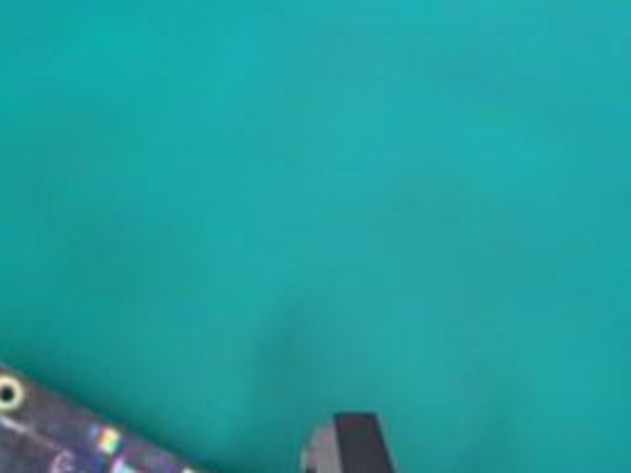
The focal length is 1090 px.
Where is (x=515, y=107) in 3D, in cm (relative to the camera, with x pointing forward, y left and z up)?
(15.3, -2.6, 1.7)

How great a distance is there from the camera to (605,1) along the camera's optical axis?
0.16 meters

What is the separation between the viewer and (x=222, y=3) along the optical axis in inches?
5.88

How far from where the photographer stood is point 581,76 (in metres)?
0.15

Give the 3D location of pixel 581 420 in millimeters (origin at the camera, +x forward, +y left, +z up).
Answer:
(150, -35, -25)

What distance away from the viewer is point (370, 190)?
14.9 centimetres

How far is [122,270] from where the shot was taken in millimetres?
144

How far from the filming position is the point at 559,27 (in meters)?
0.15

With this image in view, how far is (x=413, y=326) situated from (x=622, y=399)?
3.0 cm

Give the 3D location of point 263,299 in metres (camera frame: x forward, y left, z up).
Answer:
(0.146, 0.007, -0.008)

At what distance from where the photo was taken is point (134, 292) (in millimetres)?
144

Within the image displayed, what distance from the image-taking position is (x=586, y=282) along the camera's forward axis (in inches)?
5.97

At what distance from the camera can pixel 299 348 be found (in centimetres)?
14.6

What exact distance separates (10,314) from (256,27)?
0.05 meters
